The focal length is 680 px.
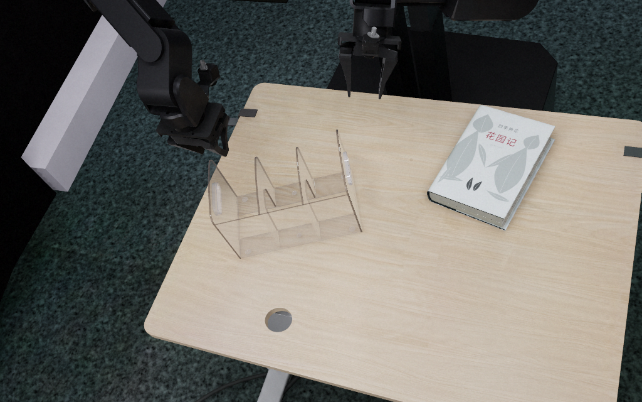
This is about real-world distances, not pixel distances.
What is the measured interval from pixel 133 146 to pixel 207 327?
52.14 inches

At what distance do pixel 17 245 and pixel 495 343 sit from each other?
67.21 inches

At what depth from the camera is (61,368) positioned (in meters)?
1.984

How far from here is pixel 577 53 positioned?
2.155 m

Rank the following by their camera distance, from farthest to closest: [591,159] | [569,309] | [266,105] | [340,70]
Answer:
[340,70]
[266,105]
[591,159]
[569,309]

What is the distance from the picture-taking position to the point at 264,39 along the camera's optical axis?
8.280 ft

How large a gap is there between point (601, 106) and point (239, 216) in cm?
125.5

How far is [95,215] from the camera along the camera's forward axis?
2262 millimetres

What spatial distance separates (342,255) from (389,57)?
1.189ft

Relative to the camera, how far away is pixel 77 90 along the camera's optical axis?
7.882 feet

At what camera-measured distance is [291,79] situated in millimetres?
2384

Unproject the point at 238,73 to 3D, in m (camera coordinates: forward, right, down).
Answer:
(2.461, -0.298, -0.461)

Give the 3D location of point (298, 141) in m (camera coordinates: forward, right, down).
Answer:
(1.393, -0.047, -0.121)

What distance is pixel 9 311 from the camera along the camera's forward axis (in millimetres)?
2136

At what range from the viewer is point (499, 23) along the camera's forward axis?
90.41 inches

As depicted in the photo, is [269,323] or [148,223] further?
[148,223]

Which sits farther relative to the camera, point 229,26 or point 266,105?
point 229,26
